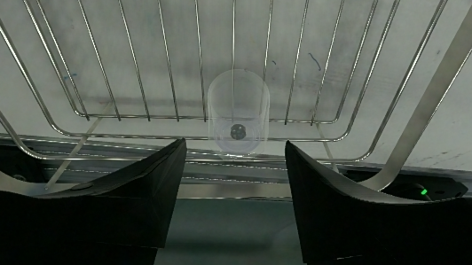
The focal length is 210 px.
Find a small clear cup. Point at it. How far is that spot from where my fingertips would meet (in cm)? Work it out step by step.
Where the fingertips would meet: at (233, 138), depth ≈ 14.1 cm
Small clear cup: at (232, 108), depth ≈ 15.1 cm
Ahead = object depth - fingertip depth = 15.1 - 14.1 = 1.0 cm
Right of the fingertips ≈ -0.2 cm
Down from the fingertips ≈ -2.0 cm
Total distance = √(ahead² + right² + down²) = √(1.0² + (-0.2)² + (-2.0)²) = 2.2 cm
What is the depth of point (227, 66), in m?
0.224
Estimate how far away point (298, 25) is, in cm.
20.5
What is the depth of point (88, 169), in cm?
28.6
